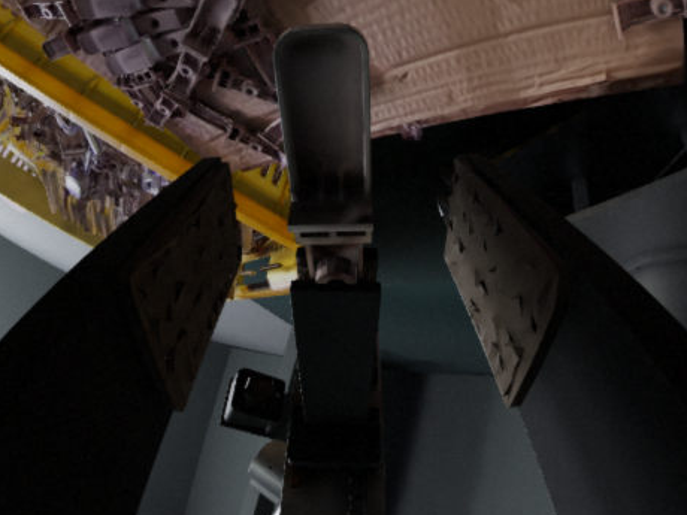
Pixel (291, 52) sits 7.2 cm from the camera.
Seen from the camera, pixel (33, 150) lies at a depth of 59.4 cm.
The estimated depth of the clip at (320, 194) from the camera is 9.5 cm.
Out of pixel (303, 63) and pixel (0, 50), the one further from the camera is pixel (0, 50).
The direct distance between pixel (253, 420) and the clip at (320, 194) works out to 12.0 cm.
